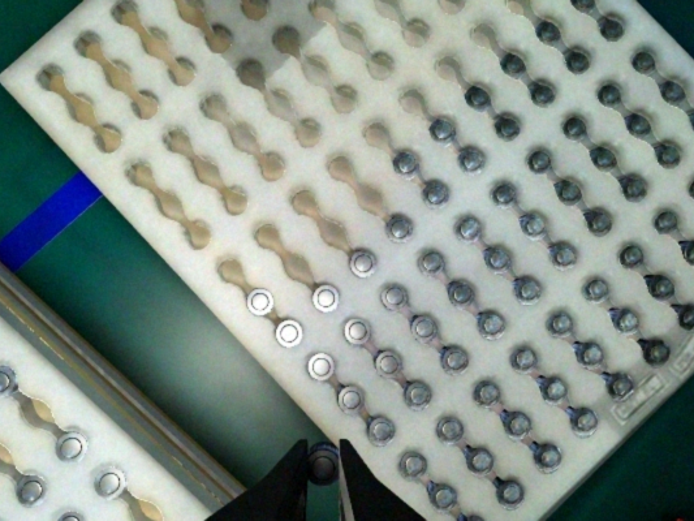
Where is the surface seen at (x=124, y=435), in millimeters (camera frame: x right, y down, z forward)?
(-88, 69, 128)

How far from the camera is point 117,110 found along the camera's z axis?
0.478 ft

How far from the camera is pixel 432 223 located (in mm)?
151

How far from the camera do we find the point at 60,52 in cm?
14.5

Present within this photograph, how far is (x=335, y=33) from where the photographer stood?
0.152 meters

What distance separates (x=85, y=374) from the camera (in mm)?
136

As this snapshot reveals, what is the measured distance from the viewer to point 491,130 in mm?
154

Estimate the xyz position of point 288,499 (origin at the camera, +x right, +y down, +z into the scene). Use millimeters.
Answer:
(-13, 52, 72)

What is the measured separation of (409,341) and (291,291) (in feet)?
0.187

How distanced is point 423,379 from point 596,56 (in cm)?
16.6

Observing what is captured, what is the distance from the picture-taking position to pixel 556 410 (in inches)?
5.98

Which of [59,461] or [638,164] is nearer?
[59,461]

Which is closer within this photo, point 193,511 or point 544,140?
point 193,511

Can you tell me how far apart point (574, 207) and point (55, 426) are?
24.5cm

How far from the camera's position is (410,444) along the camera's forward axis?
0.485 feet

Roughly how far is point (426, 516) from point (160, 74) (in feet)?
0.750

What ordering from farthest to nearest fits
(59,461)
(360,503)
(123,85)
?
(123,85)
(59,461)
(360,503)
